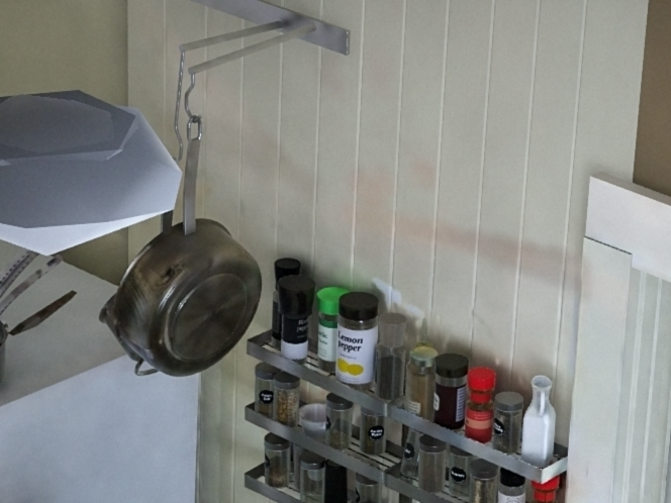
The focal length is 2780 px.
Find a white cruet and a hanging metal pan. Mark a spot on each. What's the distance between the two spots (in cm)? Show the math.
White cruet: pixel (538, 457), depth ≈ 426.9 cm
Hanging metal pan: pixel (181, 327), depth ≈ 431.8 cm
Offset in the image plane ≈ 58.7 cm
Depth offset = 431.8 - 426.9 = 4.9 cm
Total distance = √(offset in the image plane² + depth offset²) = √(58.7² + 4.9²) = 58.9 cm
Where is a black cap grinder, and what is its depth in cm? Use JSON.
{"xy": [301, 304], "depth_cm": 448.3}
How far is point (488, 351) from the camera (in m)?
4.347
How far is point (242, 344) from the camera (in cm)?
472.5
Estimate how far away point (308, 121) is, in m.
4.439
